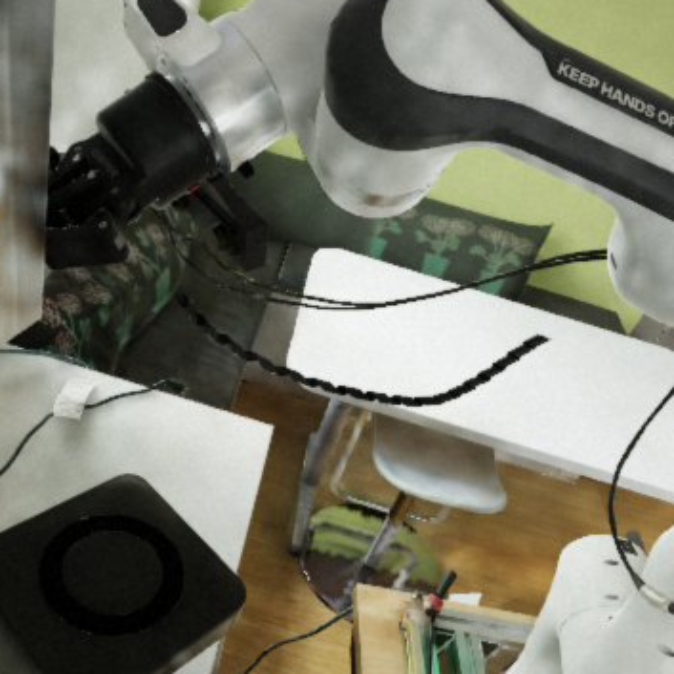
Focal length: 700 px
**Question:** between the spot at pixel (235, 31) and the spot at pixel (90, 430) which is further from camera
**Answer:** spot at pixel (90, 430)

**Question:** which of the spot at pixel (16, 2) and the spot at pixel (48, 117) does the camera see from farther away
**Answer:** spot at pixel (48, 117)

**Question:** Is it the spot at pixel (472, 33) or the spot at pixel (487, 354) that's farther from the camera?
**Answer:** spot at pixel (487, 354)

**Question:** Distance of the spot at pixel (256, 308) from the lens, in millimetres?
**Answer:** 2294

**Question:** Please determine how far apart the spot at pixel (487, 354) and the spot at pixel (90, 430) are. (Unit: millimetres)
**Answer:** 1258

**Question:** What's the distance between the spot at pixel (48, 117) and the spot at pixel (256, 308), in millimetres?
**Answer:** 1913

